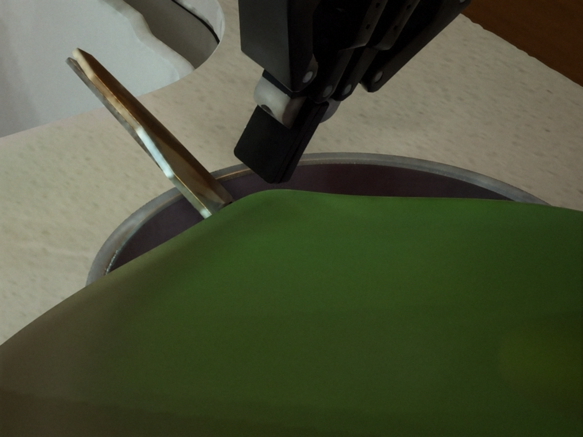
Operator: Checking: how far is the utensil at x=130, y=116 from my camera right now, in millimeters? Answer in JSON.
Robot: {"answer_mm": 816}
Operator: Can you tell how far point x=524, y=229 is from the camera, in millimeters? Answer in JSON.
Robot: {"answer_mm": 544}
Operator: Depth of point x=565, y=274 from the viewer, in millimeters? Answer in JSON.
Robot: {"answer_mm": 526}
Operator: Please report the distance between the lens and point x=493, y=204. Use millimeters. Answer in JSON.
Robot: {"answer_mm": 555}
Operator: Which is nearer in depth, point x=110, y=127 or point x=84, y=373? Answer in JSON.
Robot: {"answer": "point x=84, y=373"}
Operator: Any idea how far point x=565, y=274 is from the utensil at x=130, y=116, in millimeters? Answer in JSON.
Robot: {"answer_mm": 323}
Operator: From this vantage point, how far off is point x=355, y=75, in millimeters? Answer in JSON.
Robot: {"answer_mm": 776}
